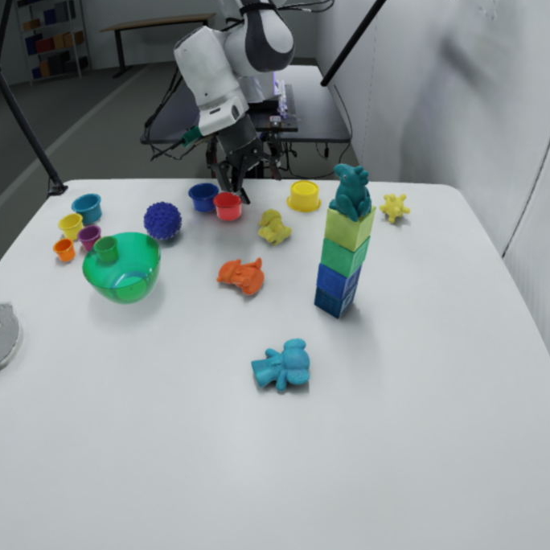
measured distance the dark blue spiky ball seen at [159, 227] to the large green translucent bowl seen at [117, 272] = 131 millimeters
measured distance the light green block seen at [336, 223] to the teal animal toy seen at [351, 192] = 58 millimeters
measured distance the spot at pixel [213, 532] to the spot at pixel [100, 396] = 273 millimeters
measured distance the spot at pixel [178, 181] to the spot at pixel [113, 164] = 1632 millimeters
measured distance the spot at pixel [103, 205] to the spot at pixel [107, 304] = 356 millimeters
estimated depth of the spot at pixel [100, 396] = 506 millimeters
